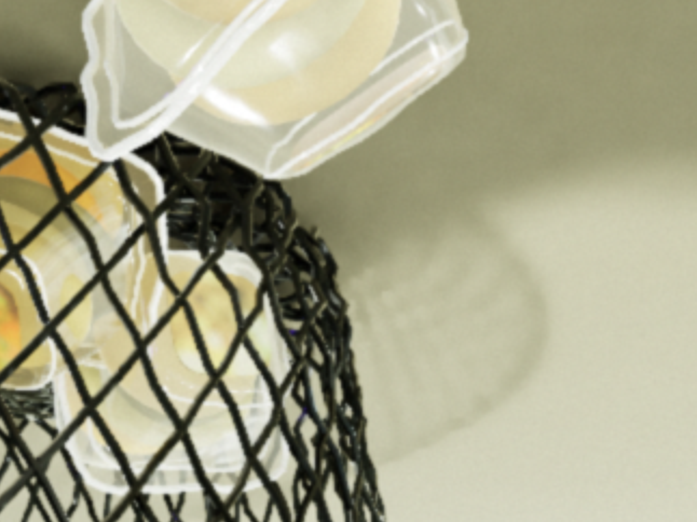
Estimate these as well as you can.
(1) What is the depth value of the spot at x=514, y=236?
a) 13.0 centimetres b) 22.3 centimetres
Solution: b
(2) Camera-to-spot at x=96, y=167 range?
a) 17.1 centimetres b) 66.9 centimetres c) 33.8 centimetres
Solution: a
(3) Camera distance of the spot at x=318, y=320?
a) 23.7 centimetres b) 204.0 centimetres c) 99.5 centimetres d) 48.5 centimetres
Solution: a
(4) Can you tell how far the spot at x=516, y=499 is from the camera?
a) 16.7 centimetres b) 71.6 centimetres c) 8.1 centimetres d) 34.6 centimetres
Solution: d
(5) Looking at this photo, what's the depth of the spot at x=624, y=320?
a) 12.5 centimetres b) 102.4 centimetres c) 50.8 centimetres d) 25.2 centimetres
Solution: d
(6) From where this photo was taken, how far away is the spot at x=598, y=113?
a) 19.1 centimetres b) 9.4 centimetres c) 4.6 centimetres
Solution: a
